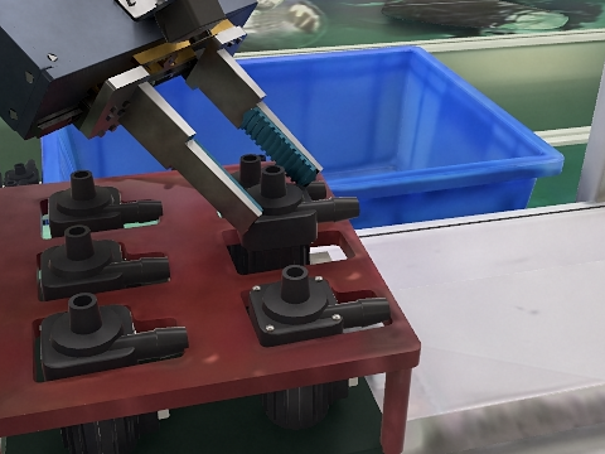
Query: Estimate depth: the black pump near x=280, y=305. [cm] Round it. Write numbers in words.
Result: Thirty-six centimetres
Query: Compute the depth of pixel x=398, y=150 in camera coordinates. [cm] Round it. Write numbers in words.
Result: One hundred six centimetres
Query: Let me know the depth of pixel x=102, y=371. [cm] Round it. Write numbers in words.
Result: Thirty-four centimetres
